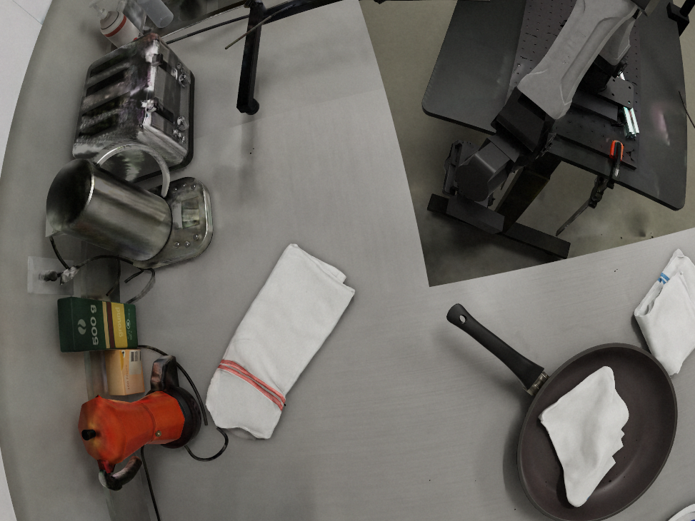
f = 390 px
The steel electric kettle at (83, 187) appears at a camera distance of 0.51 m.
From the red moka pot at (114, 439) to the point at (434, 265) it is 1.33 m.
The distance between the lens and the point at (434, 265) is 1.57 m.
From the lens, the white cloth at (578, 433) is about 0.53 m away.
